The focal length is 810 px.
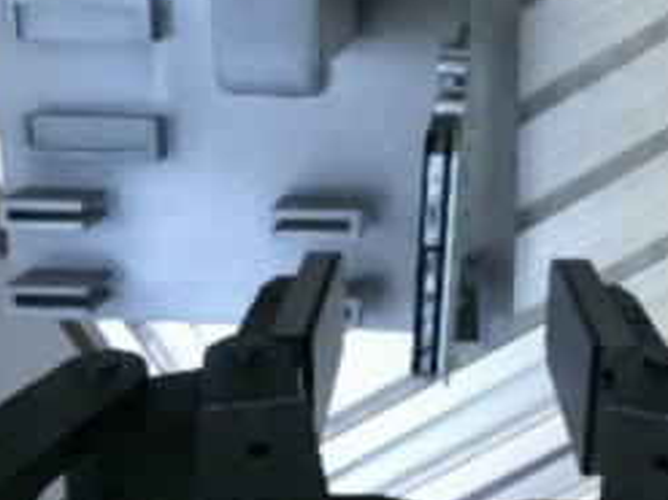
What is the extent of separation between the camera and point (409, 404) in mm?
366

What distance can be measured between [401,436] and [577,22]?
7.70 inches

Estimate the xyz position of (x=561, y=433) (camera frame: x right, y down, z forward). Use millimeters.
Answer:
(102, 79, 359)

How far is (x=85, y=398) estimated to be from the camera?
105 millimetres

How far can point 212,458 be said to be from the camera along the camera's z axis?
85 millimetres

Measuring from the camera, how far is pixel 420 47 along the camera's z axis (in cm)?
31.2

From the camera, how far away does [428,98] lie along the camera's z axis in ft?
1.043

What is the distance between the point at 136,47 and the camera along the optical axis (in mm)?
329

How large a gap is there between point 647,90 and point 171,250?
0.687 ft

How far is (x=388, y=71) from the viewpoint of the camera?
12.49 inches

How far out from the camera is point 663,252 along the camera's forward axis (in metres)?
0.334

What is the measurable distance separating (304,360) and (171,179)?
23.5 centimetres

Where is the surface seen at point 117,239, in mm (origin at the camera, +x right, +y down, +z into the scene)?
(-90, -7, 356)
